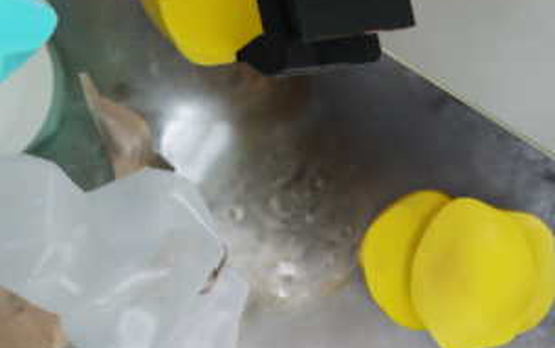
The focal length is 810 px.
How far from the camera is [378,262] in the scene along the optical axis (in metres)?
0.499

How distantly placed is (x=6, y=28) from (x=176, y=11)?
4.71 inches

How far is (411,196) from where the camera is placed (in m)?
0.500

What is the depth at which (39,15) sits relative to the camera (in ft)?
1.049

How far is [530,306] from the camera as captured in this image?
495 millimetres

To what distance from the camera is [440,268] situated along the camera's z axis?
49.1cm

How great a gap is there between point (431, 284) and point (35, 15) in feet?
0.939

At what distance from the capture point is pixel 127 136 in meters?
0.466

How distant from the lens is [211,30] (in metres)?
0.424

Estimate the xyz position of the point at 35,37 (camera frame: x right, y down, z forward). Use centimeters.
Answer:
(-9.7, -5.5, 32.0)

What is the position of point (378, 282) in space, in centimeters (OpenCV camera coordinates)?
(6.1, 6.6, 49.9)

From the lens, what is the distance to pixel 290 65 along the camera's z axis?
1.172 ft

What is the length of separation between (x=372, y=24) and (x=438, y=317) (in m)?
0.207
